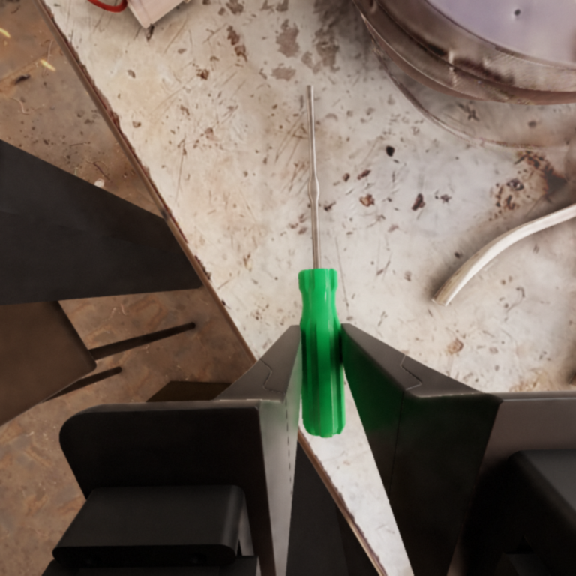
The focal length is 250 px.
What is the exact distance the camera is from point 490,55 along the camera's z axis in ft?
0.275

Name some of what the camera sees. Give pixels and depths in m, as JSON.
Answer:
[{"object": "small green handled screwdriver", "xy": [322, 336], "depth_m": 0.098}, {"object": "curved white rod", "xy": [494, 244], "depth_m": 0.125}]

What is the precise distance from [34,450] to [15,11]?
169.0 cm

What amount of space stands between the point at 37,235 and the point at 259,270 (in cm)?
28.5

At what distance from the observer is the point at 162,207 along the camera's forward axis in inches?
5.50

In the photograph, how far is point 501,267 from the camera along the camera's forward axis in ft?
0.448

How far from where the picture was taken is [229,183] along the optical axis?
0.449 ft

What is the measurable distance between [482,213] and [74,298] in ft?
1.771

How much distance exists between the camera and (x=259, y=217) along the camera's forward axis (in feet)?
0.451

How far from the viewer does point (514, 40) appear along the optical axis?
81mm

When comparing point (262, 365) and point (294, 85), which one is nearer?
point (262, 365)

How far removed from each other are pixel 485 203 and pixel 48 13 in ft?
0.835

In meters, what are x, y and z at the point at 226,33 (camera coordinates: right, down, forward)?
(-0.033, -0.135, 0.135)

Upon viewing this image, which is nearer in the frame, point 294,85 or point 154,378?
point 294,85

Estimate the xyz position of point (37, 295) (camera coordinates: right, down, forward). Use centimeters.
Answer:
(-34.2, 1.0, 34.8)

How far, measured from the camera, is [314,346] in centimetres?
10.0

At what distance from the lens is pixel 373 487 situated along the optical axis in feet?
0.462

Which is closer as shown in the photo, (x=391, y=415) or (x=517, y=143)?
(x=391, y=415)
